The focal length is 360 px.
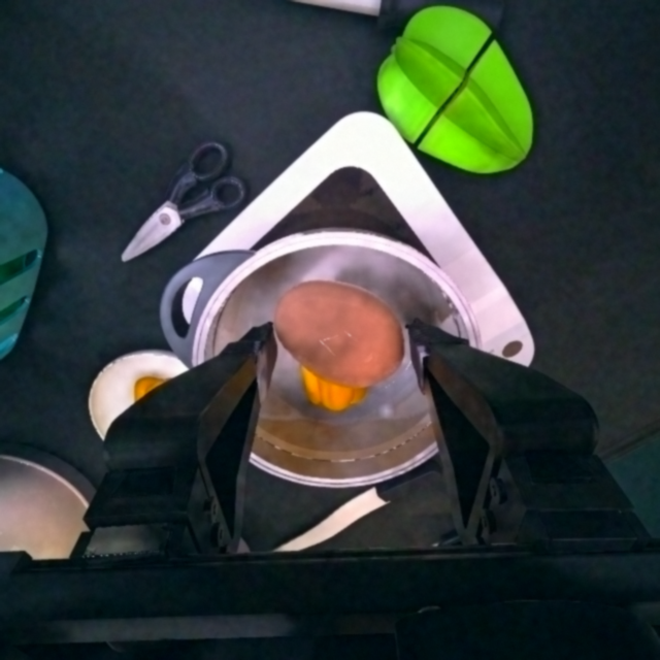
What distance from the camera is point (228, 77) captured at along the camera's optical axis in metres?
0.18

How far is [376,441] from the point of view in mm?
183

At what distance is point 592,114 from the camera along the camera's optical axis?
0.19 m

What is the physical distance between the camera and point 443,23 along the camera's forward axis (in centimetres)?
15.1

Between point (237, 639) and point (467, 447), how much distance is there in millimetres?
76

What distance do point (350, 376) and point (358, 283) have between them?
6.7 cm

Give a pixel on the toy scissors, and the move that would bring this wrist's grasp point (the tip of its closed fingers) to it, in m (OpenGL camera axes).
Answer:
(208,201), offset (-0.072, 0.071, -0.046)

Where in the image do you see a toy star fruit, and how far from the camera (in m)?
(432, 73), 0.149 m

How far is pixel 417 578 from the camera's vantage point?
5.8 centimetres

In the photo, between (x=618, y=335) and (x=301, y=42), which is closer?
(x=301, y=42)

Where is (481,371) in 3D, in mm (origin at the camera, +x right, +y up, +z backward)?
(40, -11, -95)

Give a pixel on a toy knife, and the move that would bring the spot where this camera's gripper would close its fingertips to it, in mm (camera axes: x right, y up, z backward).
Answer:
[375,494], offset (32, -129, -129)

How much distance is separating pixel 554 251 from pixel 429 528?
24.1 cm

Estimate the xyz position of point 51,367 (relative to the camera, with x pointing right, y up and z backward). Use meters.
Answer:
(-0.192, -0.026, -0.249)

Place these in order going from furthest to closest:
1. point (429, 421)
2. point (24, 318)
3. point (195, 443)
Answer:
point (24, 318), point (429, 421), point (195, 443)

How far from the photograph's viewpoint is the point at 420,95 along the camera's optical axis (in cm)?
16.2

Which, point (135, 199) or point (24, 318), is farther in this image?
point (24, 318)

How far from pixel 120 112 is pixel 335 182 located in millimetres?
123

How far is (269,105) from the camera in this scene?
188mm

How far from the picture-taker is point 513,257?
0.716 feet

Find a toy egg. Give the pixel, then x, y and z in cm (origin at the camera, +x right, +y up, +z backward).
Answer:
[323, 330], at (-0.2, 0.0, -13.0)
